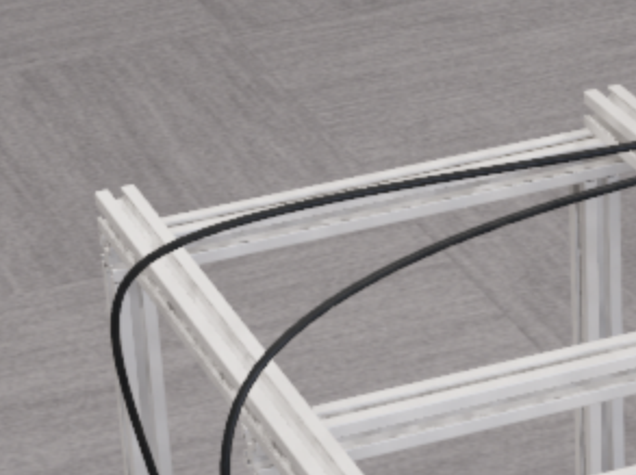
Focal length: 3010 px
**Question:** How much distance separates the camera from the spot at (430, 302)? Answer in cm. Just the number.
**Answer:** 264

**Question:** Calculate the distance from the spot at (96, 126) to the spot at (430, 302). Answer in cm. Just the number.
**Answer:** 54

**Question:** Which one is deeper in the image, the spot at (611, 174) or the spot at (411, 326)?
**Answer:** spot at (411, 326)

